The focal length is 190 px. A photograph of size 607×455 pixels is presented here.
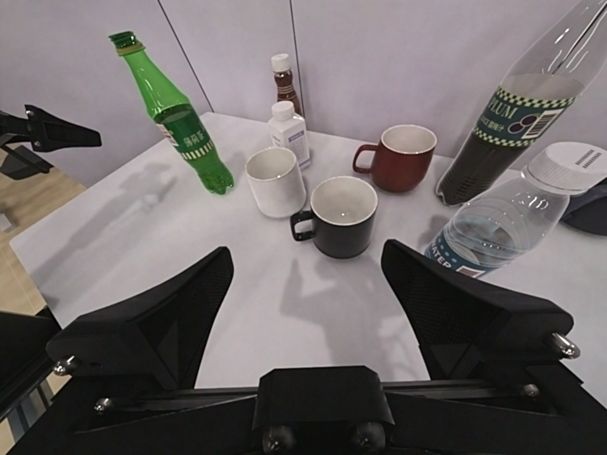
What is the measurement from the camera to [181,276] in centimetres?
8.5

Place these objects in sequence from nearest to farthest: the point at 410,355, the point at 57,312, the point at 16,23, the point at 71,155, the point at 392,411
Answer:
the point at 392,411 < the point at 410,355 < the point at 57,312 < the point at 16,23 < the point at 71,155

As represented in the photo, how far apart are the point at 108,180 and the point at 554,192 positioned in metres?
0.772

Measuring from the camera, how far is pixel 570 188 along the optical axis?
11.1 centimetres

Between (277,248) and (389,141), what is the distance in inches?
10.79

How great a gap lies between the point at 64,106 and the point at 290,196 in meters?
0.566

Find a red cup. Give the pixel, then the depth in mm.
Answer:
(406, 142), 333 mm

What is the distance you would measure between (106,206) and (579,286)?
0.819m

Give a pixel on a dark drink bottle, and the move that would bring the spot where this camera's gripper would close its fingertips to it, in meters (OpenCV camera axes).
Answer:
(580, 45), offset (0.216, -0.162, 0.023)

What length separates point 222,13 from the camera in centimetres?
39.5

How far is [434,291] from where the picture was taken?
0.077 metres

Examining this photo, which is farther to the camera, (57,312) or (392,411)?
(57,312)

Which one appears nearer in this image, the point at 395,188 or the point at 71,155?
the point at 395,188

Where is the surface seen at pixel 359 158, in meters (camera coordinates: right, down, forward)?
(0.122, -0.151, 0.405)

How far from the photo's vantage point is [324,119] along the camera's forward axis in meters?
0.456

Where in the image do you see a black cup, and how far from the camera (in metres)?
(334,209), 0.315 metres

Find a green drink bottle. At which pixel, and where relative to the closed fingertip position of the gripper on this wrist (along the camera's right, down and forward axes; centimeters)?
[153, 92], offset (-19.8, -19.4, 11.8)

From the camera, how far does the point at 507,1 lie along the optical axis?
0.726 feet

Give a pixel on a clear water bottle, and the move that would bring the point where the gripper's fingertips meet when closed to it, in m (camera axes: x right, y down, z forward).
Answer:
(503, 219), offset (0.149, -0.024, 0.017)

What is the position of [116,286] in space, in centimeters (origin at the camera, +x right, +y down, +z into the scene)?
(-30.7, 9.7, 30.4)

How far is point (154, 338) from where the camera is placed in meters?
0.060

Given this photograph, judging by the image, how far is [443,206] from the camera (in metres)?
0.308

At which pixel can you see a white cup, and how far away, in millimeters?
[263,177], 352 millimeters
